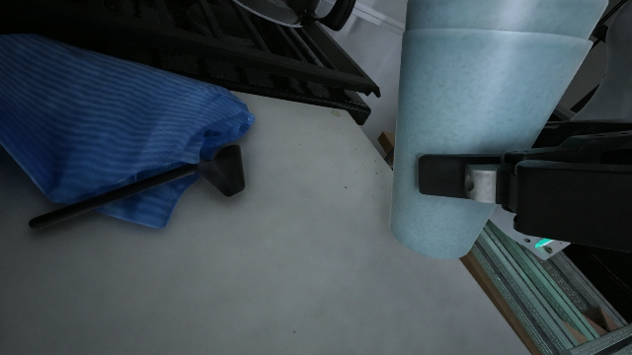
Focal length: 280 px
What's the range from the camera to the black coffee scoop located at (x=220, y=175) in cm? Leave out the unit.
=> 18
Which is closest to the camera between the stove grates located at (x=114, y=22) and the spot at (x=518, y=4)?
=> spot at (x=518, y=4)
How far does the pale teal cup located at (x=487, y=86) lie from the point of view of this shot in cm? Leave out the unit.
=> 13
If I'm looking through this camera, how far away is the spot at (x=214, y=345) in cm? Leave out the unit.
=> 13
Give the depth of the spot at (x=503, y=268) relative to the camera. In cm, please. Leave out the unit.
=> 46
